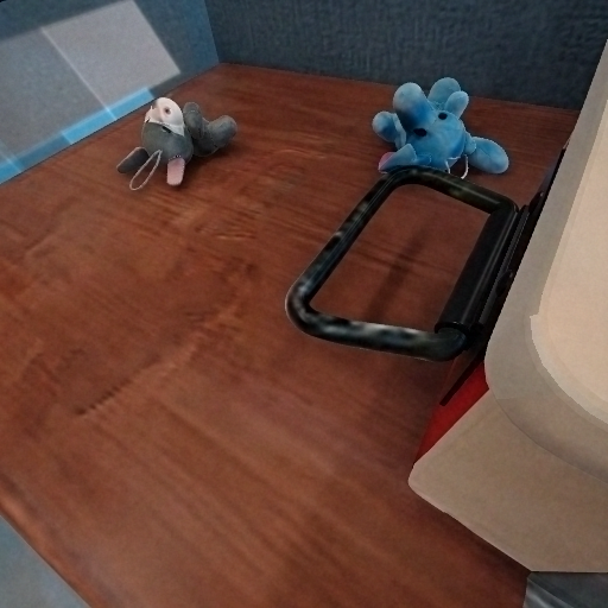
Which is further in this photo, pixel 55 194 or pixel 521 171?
pixel 55 194

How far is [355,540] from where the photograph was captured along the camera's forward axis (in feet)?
0.333

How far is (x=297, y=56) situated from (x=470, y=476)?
0.401 meters

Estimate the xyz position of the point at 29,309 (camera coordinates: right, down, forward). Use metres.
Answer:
(-0.145, 0.003, 0.169)

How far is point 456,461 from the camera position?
0.225ft

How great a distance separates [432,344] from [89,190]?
259 mm

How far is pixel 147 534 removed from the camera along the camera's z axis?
106 mm

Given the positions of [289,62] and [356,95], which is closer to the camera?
[356,95]

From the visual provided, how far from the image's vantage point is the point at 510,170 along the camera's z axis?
8.36 inches

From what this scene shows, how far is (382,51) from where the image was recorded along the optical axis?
0.295 meters

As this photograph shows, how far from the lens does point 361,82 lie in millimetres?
316

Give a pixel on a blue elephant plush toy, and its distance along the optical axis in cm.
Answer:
(436, 121), 18.7 cm

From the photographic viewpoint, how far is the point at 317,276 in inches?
4.27

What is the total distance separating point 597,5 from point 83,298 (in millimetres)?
374

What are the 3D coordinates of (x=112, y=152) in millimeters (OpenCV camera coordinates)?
(-159, -126, 266)

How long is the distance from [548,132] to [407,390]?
0.783 ft

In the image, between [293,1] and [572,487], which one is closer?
[572,487]

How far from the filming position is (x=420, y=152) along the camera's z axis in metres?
0.195
